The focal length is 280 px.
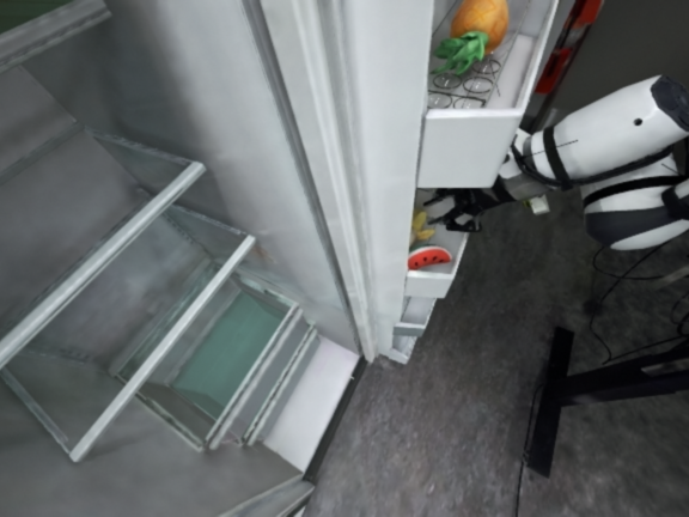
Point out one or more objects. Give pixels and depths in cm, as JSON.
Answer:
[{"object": "pineapple plush toy", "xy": [468, 25], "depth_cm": 39.8}]

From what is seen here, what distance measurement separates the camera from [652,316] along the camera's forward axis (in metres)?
1.349

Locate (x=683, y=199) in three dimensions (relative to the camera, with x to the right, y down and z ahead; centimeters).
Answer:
(37.1, -6.4, 30.6)

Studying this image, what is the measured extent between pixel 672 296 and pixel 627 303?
8.62 inches

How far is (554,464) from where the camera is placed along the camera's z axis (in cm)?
111.2

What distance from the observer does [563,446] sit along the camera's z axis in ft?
3.729

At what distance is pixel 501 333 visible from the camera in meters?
1.388

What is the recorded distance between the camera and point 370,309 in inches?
29.96

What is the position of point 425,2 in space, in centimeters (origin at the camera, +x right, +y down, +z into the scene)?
(5.9, -18.3, 20.1)

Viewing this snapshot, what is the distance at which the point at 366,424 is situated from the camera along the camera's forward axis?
1.256 metres

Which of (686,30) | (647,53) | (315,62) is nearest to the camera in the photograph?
(315,62)

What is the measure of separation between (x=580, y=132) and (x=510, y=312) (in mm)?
1311

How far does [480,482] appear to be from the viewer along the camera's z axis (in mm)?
1109

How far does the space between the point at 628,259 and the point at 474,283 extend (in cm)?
82.4

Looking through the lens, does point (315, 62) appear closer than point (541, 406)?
Yes

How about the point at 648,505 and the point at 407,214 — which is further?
the point at 648,505

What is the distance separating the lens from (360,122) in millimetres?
302

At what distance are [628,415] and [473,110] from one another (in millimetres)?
1600
